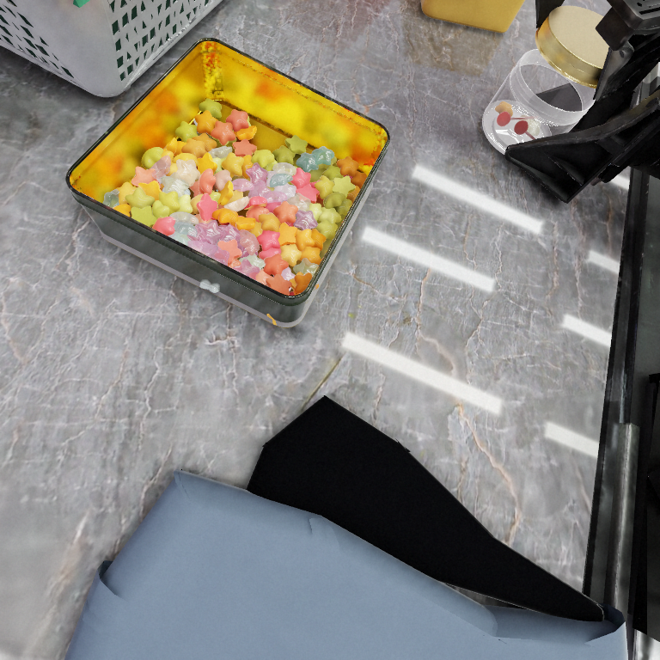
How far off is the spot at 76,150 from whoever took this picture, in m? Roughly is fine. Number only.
0.29
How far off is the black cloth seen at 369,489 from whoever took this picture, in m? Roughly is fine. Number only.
0.23
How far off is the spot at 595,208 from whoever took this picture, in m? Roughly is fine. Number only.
0.37
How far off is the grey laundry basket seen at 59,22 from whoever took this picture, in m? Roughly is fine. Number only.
0.23
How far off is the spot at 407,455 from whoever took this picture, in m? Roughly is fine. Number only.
0.24
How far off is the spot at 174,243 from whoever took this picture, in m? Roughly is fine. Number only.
0.22
